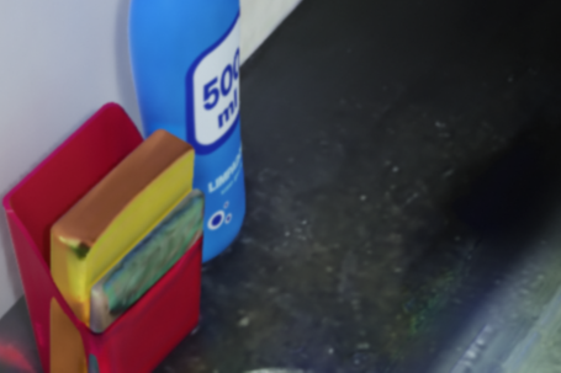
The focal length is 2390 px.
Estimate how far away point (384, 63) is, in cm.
127.2
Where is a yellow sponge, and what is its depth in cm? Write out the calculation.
Location: (155, 186)
Endpoints: (61, 293), (193, 170)
Span in the image = sqrt((193 - 61)^2 + (293 - 170)^2) = 180 px
True span ≈ 8.3 cm
Depth = focal length * true span / span in the image = 2390 * 8.3 / 180 = 110.2 cm
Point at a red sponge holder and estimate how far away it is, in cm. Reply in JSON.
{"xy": [94, 139], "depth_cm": 109.4}
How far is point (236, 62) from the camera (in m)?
1.11
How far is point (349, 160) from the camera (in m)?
1.22
